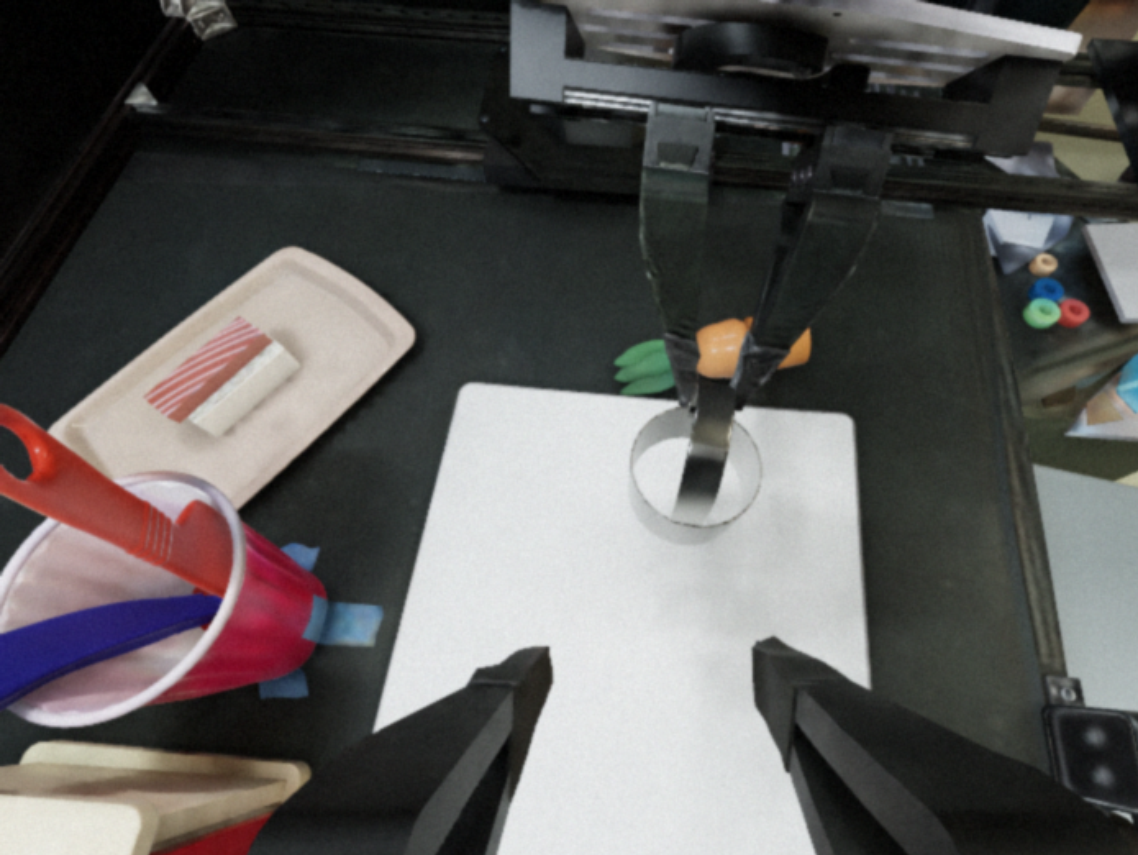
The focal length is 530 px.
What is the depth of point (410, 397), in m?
0.379
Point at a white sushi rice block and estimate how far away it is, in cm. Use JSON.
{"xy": [274, 358], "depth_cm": 36.1}
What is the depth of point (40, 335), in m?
0.396
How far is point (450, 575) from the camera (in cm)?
32.5
